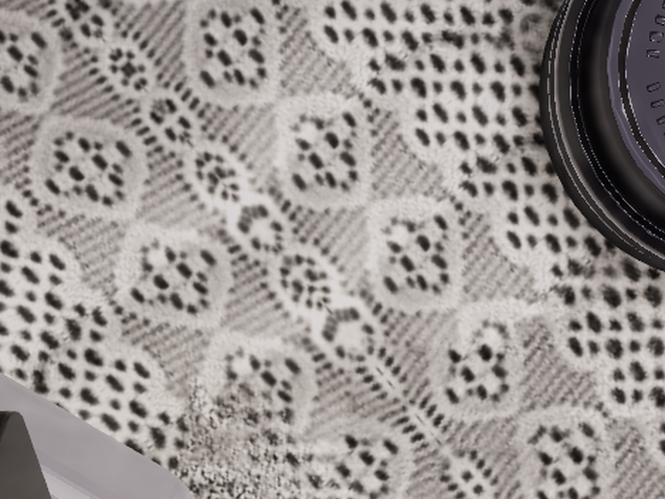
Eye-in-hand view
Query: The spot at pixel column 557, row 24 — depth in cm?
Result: 21.7 cm
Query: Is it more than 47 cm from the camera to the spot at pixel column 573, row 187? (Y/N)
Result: N
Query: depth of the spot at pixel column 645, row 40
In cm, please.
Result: 19.8 cm
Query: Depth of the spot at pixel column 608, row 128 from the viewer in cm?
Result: 19.8 cm
